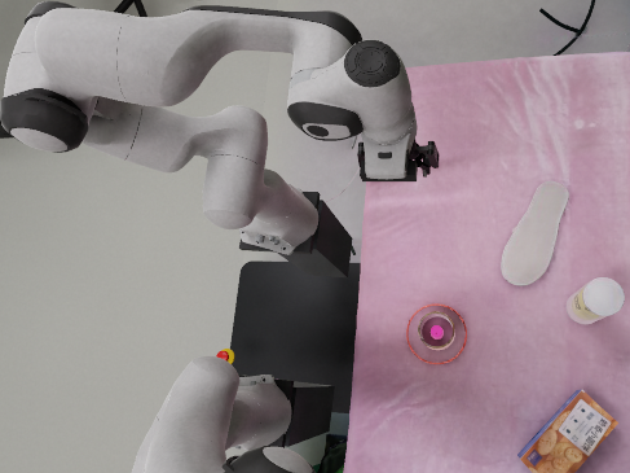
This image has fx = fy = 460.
d(the insole near 545,209, the spot at 589,68) (inches) ... 16.3
estimated depth of the insole near 545,209 (inches) ... 42.6
the spot at 589,68 distance from viewpoint (inches) ... 45.7
the spot at 560,232 to the spot at 477,165 dist (inches) ... 10.6
camera-to-spot at 594,167 distance (inches) ... 42.6
depth to the spot at 560,232 (inches) ... 41.7
